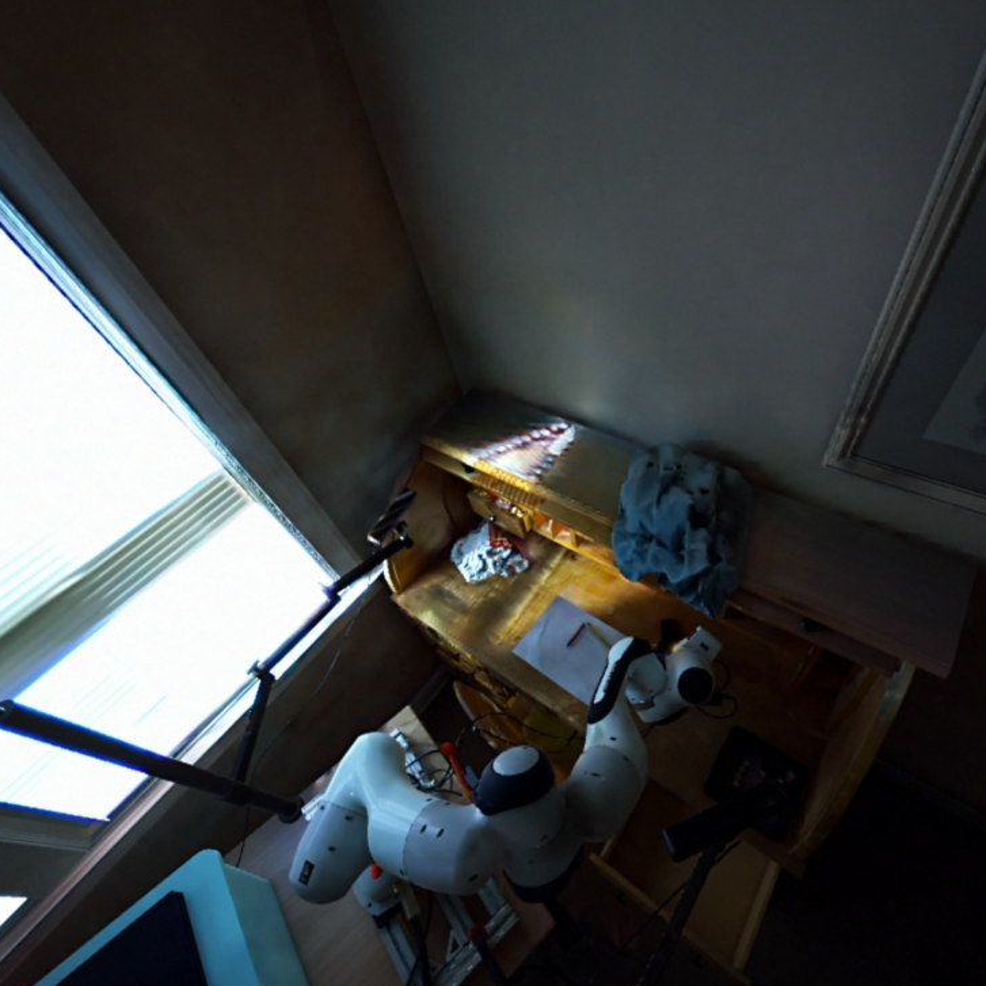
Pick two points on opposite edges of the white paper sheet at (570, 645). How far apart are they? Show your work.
Physical size ≈ 21.1 cm
Edge pixels: (550, 678), (591, 615)
Size in the image = √((591 − 550)² + (678 − 615)²) = 75 px
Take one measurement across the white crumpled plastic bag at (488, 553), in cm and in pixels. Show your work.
Physical size ≈ 17.9 cm
Edge pixels: (461, 572), (509, 540)
Size in the image = √((509 − 461)² + (572 − 540)²) = 58 px
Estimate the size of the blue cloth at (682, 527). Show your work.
Physical size ≈ 29.2 cm
Edge pixels: (658, 584), (711, 459)
Size in the image = √((711 − 658)² + (584 − 459)²) = 136 px
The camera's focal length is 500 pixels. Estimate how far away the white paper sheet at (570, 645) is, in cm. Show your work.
Distance from the camera = focal length × physical size ÷ size in the image = 500 × 21.1 ÷ 75 = 140.7 cm
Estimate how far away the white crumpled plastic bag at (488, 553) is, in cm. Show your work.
Distance from the camera = focal length × physical size ÷ size in the image = 500 × 17.9 ÷ 58 = 154.3 cm
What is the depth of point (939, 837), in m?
1.622
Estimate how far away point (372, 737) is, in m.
0.891
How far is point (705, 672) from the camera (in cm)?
96.6
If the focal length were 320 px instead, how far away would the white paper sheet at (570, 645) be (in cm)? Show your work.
Distance from the camera = focal length × physical size ÷ size in the image = 320 × 21.1 ÷ 75 = 90.0 cm
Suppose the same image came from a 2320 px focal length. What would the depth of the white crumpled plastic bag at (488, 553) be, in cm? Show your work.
Distance from the camera = focal length × physical size ÷ size in the image = 2320 × 17.9 ÷ 58 = 716.0 cm
